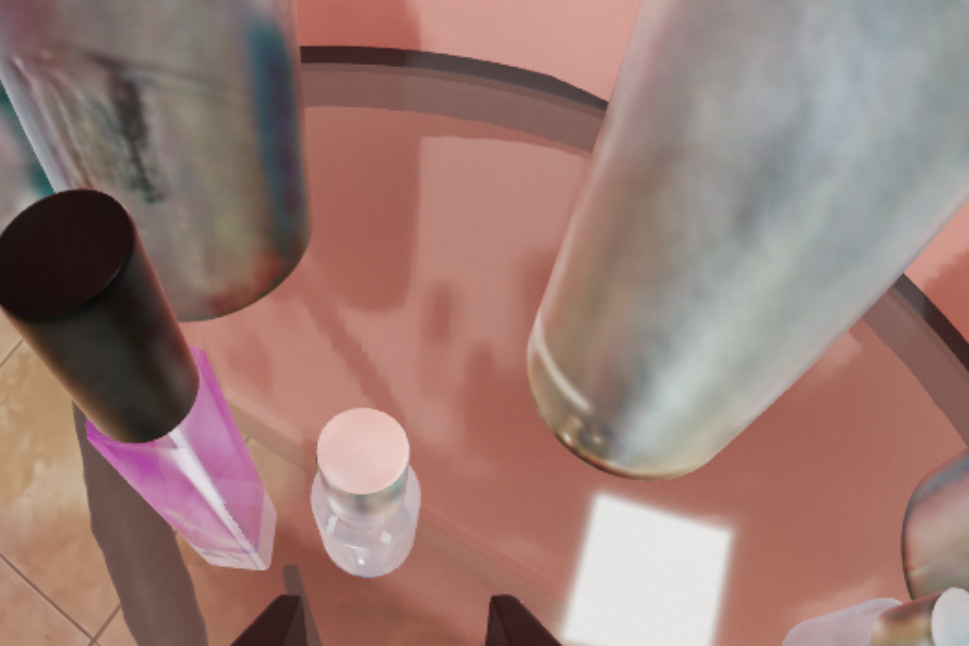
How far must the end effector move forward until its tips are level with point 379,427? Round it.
about 4 centimeters

